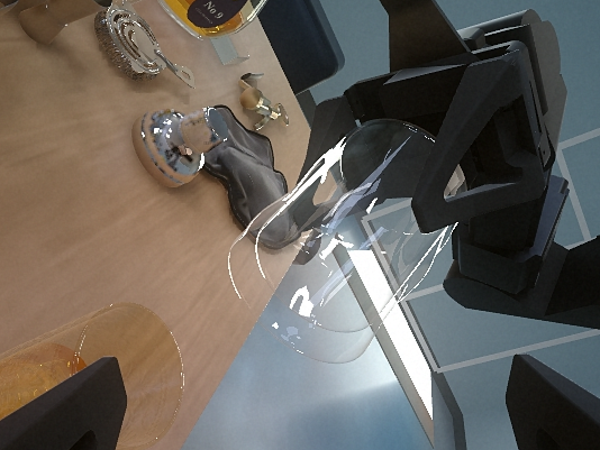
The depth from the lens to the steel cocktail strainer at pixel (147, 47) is 54.2 centimeters.
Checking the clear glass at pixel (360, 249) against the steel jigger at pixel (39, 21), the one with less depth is the clear glass.
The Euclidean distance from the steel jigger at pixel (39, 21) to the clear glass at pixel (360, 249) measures 39.9 centimeters.
